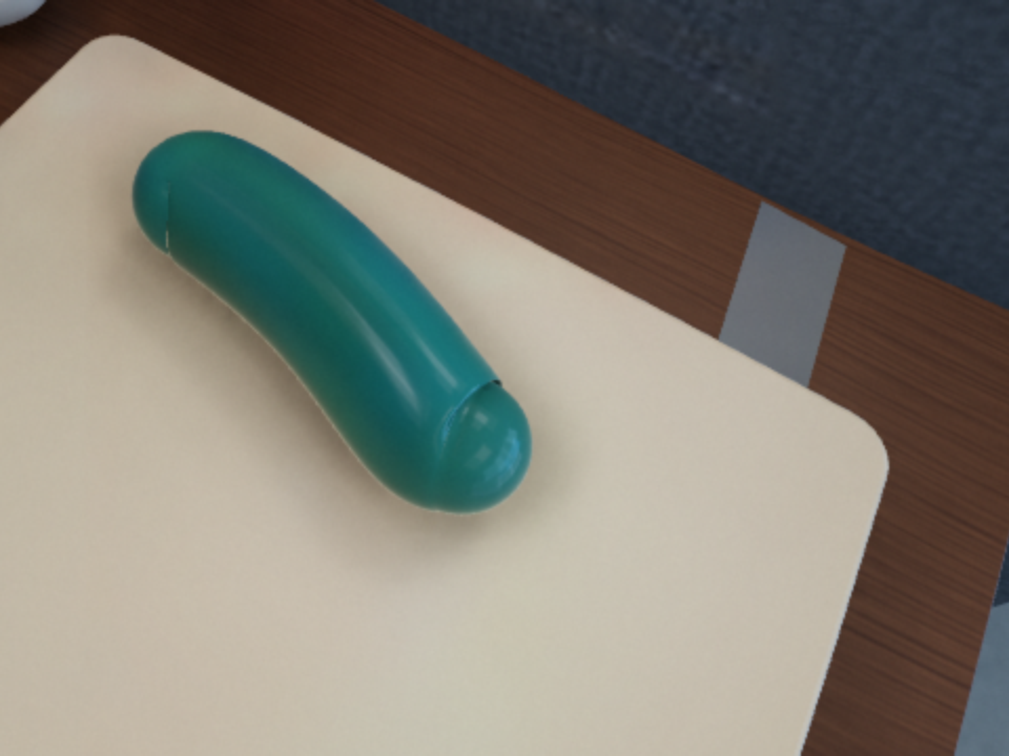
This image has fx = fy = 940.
Let me know the length of the green cucumber toy @ (284,271). Tell me briefly.
Answer:
6.7 cm end to end.
Give me the width of the green cucumber toy @ (284,271), please. Tell me briefly.
Answer:
2.1 cm wide.
What's the range from the camera to the green cucumber toy @ (284,271)? Answer in a sentence.
Answer:
The camera is 12.3 cm from the green cucumber toy @ (284,271).
